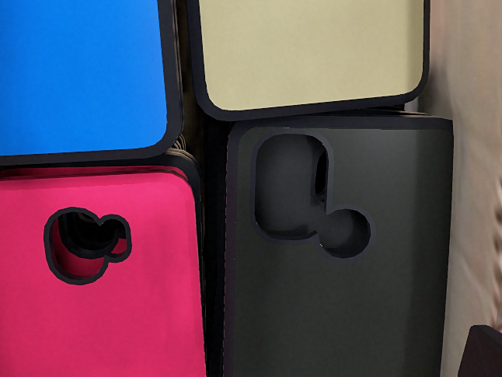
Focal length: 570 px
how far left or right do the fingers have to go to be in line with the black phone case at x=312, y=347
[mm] 30 right
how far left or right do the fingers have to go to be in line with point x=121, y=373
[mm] 34 left
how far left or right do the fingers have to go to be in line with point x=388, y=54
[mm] 50 right
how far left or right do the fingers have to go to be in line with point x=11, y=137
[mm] 61 left
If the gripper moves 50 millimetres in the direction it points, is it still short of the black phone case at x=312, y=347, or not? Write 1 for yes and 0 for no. 1
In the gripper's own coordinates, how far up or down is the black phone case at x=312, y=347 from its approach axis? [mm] 64 down
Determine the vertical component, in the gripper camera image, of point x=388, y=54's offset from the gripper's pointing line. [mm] 30 up
